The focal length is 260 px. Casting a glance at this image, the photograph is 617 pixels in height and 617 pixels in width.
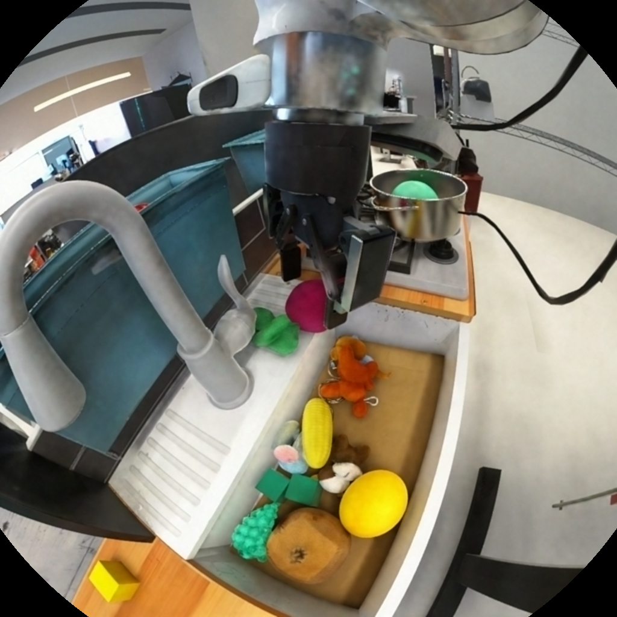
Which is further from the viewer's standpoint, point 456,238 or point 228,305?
point 456,238

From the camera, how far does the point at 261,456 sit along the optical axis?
0.24 metres

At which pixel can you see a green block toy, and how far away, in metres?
[275, 480], 0.232 metres

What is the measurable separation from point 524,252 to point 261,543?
5.767ft

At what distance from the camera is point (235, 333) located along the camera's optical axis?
207 millimetres

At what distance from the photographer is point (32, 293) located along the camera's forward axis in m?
0.13

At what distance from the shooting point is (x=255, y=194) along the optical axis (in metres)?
0.31

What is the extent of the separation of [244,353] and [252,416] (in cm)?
7.2

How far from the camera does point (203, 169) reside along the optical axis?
0.687ft

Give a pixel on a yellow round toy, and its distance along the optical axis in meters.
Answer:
[369, 517], 0.161 meters

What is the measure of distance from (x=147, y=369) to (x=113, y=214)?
0.428ft

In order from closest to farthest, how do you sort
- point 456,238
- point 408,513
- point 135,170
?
point 408,513, point 135,170, point 456,238

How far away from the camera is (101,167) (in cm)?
21.1

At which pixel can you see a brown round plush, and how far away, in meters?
(302, 541), 0.158 meters

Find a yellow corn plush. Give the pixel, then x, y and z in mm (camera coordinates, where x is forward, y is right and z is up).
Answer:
(313, 448), at (236, 5, -140)

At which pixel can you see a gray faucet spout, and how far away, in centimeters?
[80,201], 7.8 centimeters

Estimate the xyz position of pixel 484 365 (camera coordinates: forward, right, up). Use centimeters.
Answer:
(77.5, 63.3, -20.4)

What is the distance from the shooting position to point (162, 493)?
164 millimetres

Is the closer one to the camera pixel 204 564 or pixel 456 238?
pixel 204 564

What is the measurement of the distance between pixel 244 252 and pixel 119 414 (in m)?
0.23

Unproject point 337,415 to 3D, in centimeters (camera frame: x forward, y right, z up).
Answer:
(29.7, 3.5, -12.9)

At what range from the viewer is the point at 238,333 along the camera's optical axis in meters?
0.21
